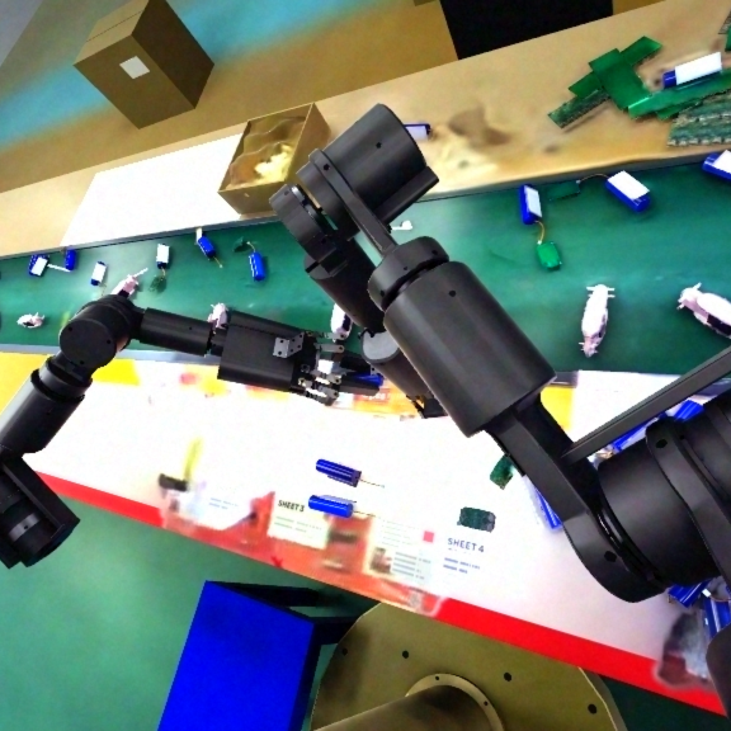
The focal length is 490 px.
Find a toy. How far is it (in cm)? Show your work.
Location: (593, 329)
Edge pixels: (589, 356), (602, 284)
Apparent size = √((602 − 589)² + (356 − 284)²) = 73 px
Physical size ≈ 9.5 cm
Distance = focal length × physical size ÷ apparent size = 490 × 9.5 ÷ 73 = 63.8 cm
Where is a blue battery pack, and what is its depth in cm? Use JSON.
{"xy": [531, 197], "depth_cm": 72.1}
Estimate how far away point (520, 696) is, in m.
0.819
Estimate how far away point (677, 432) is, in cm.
23.4
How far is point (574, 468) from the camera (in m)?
0.267
